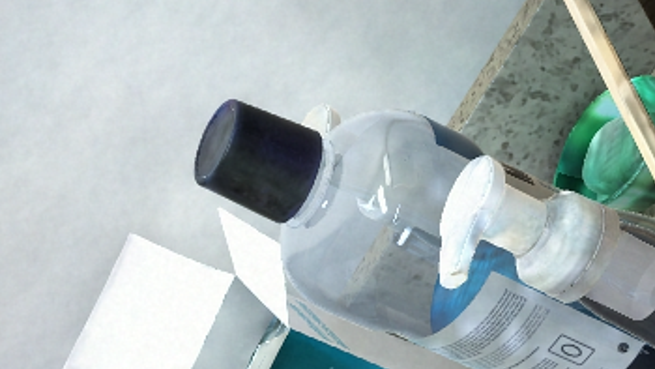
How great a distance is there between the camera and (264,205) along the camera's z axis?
1.565 m

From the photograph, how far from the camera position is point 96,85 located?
72.01 inches

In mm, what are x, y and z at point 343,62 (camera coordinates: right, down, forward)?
(8, -61, 1844)

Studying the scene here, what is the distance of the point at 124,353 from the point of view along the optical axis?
5.991 ft

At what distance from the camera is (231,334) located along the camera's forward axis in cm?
180.5

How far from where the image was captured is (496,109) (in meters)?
1.846

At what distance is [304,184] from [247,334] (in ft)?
0.847

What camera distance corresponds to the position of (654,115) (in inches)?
70.52

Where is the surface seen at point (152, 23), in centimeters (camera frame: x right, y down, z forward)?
(-8.6, -7.9, 181.8)

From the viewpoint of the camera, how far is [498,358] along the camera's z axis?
1.598 m

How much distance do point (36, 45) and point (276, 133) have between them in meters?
0.285

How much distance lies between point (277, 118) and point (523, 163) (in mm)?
318

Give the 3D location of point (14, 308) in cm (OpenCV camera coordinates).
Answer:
(-16.0, 6.3, 188.0)

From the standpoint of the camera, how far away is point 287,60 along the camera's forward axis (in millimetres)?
1839

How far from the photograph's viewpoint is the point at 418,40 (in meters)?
1.845

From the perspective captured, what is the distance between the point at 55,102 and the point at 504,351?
0.338 meters

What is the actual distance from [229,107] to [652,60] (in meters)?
0.346
